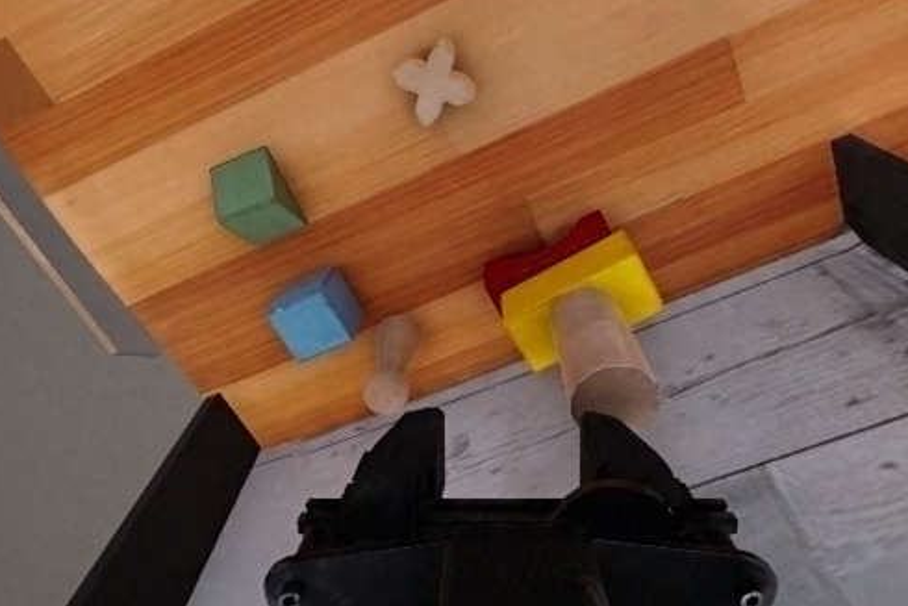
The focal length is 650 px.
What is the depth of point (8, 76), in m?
0.273
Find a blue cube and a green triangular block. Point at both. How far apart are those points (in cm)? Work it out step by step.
Blue cube: at (308, 332), depth ≈ 29.5 cm
Green triangular block: at (265, 202), depth ≈ 27.8 cm
Difference in the image plane ≈ 5.9 cm
Depth difference = 29.5 − 27.8 = 1.7 cm
Total distance = √(difference in the image plane² + depth difference²) = √(5.9² + 1.7²) = 6.1 cm
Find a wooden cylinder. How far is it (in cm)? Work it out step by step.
Location: (599, 364)
Edge pixels: (565, 388), (650, 369)
Apparent size = √((650 − 565)² + (388 − 369)²) = 87 px
True size ≈ 2.8 cm
Distance = focal length × true size ÷ apparent size = 650 × 2.8 ÷ 87 = 20.9 cm
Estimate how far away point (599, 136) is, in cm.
28.8
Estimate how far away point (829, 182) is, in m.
0.299
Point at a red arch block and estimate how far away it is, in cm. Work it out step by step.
Location: (510, 275)
Edge pixels: (487, 293), (600, 210)
Apparent size = √((600 − 487)² + (293 − 210)²) = 140 px
True size ≈ 6.6 cm
Distance = focal length × true size ÷ apparent size = 650 × 6.6 ÷ 140 = 30.6 cm
